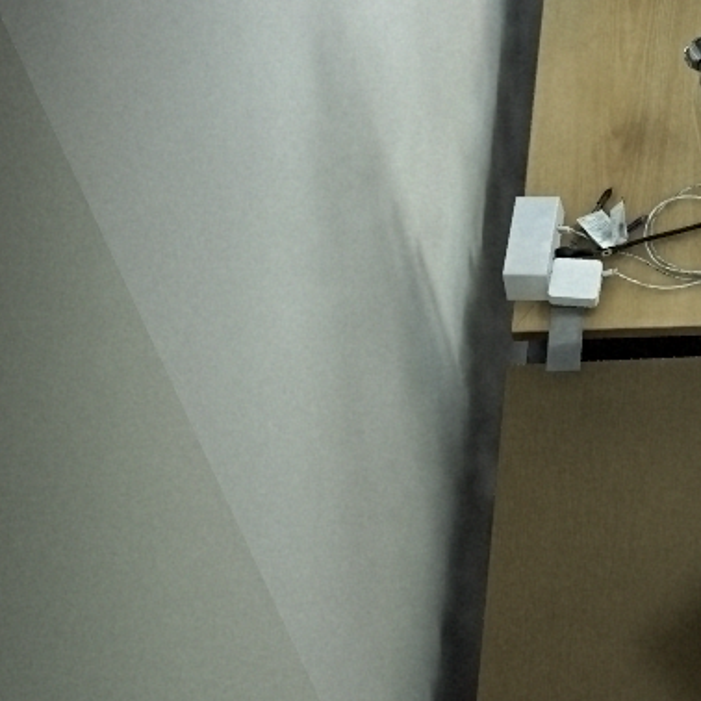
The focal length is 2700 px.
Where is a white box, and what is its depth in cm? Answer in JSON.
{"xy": [531, 284], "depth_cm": 448.9}
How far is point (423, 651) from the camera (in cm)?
418.1
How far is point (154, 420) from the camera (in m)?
2.888
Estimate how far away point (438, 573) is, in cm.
431.5
